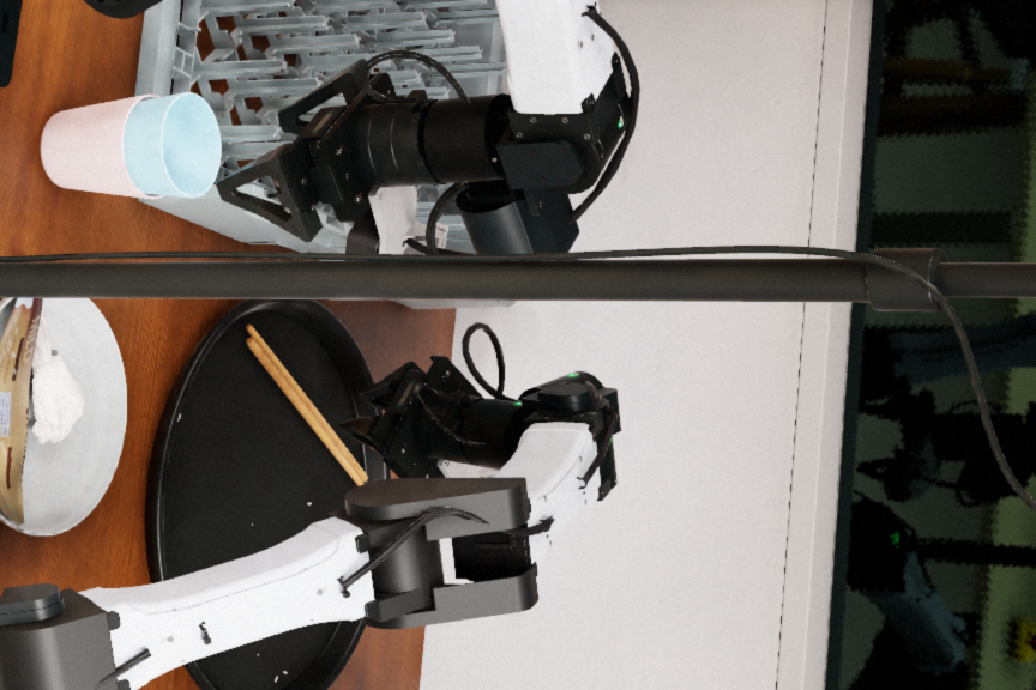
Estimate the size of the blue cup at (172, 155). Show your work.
Actual size ≈ 7.2 cm
Opposite edges: (172, 94), (172, 196)
Size in the image = 196 - 94 = 102 px
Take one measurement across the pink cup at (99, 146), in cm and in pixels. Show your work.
Actual size ≈ 6.4 cm
Opposite edges: (98, 104), (102, 192)
Size in the image = √((102 - 98)² + (192 - 104)²) = 88 px
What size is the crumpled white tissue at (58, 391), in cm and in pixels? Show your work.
Actual size ≈ 6.3 cm
Opposite edges: (57, 441), (59, 355)
Size in the image = √((59 - 57)² + (441 - 355)²) = 86 px
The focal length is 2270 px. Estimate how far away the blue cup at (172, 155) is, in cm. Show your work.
Depth = focal length × actual size / size in the image = 2270 × 7.2 / 102 = 160.2 cm
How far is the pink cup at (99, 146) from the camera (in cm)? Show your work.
Depth = focal length × actual size / size in the image = 2270 × 6.4 / 88 = 165.1 cm
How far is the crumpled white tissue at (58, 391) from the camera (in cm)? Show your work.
Depth = focal length × actual size / size in the image = 2270 × 6.3 / 86 = 166.3 cm
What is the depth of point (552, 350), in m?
2.18
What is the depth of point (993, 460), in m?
2.01
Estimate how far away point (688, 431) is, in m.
2.10
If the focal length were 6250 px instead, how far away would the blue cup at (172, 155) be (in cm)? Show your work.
Depth = focal length × actual size / size in the image = 6250 × 7.2 / 102 = 441.2 cm
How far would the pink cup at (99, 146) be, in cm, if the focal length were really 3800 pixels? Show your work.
Depth = focal length × actual size / size in the image = 3800 × 6.4 / 88 = 276.4 cm
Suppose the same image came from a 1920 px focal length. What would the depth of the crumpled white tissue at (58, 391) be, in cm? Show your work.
Depth = focal length × actual size / size in the image = 1920 × 6.3 / 86 = 140.7 cm
